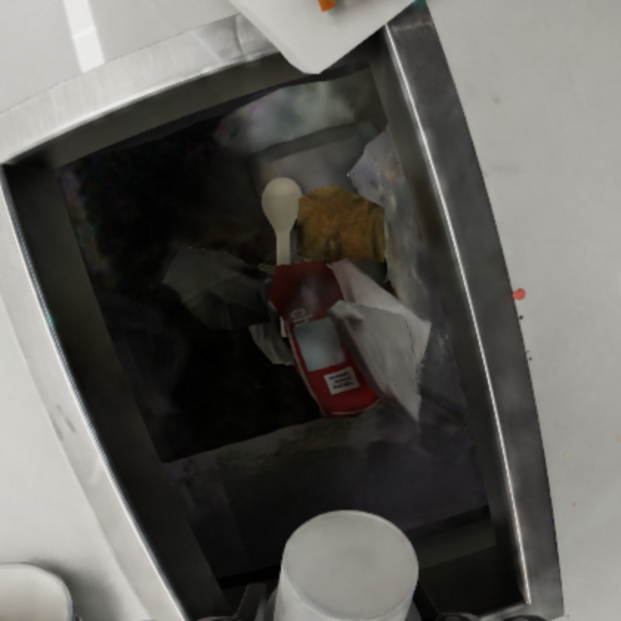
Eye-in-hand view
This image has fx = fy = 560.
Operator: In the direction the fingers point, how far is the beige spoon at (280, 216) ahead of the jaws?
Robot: 11.1 inches
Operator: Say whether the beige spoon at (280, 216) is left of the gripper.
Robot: Yes
